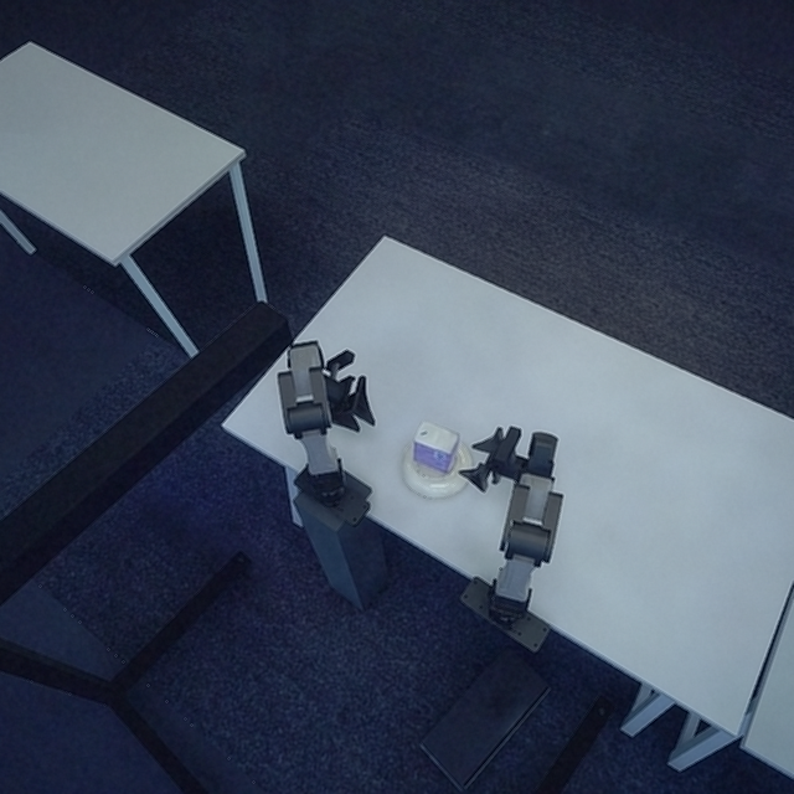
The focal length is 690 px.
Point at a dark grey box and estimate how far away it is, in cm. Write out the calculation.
Pixel: (510, 700)
Opposite edges: (440, 767), (530, 667)
Apparent size = sqrt((530 - 440)^2 + (767 - 667)^2) = 135 px
Physical size ≈ 38.1 cm
Depth = focal length * physical size / apparent size = 690 * 38.1 / 135 = 194.7 cm
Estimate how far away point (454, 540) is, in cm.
167.2
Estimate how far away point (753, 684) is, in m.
1.48
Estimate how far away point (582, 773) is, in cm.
206.2
